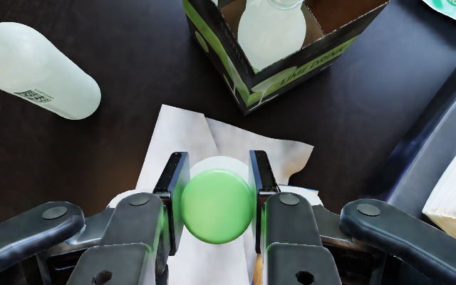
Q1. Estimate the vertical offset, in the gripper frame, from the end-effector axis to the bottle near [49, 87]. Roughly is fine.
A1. 0.02 meters up

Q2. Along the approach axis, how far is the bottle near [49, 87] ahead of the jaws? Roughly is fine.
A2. 0.11 meters

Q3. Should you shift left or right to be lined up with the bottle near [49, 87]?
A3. left

